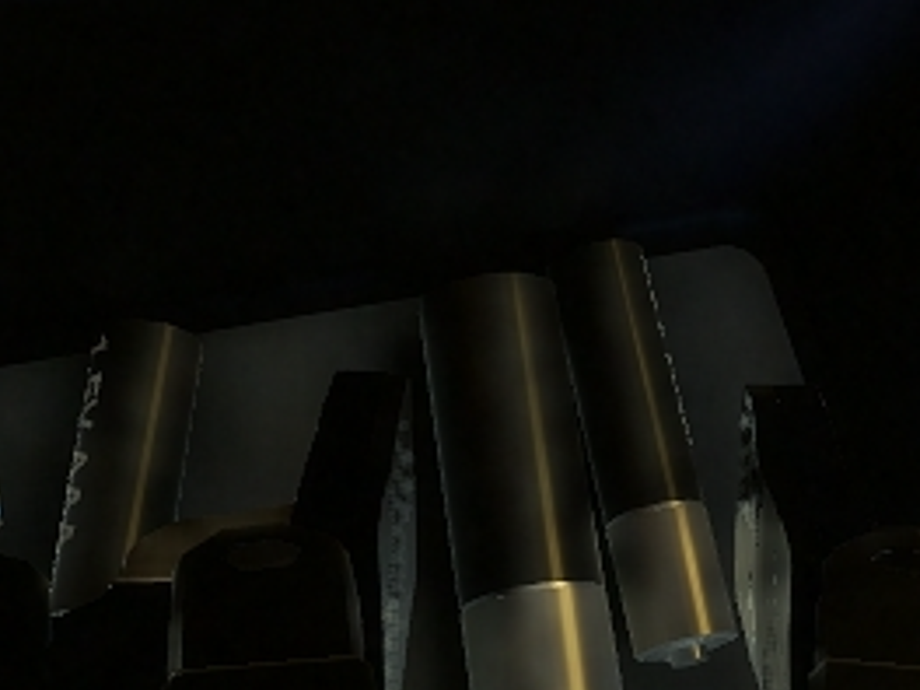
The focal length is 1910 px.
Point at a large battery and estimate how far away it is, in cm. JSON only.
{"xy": [533, 583], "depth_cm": 17.6}
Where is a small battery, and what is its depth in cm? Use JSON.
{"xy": [606, 355], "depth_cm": 19.2}
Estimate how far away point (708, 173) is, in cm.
20.4
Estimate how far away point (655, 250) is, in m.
0.209
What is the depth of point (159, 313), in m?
0.192
